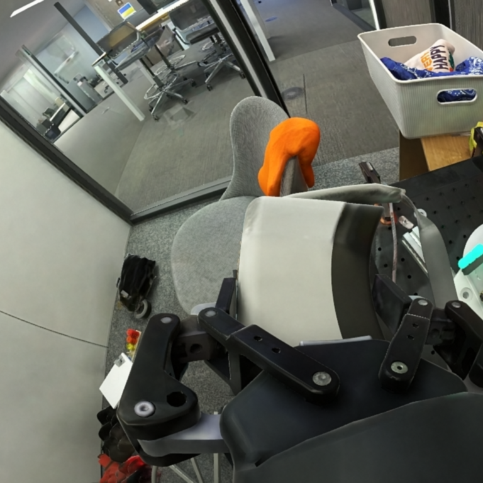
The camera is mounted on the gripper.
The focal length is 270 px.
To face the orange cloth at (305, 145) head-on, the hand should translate 2 inches right and 4 inches up.
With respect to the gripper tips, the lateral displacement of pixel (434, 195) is 9 inches right.
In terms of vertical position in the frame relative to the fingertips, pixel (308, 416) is further down.
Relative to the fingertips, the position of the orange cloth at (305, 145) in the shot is higher.
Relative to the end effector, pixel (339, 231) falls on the right.
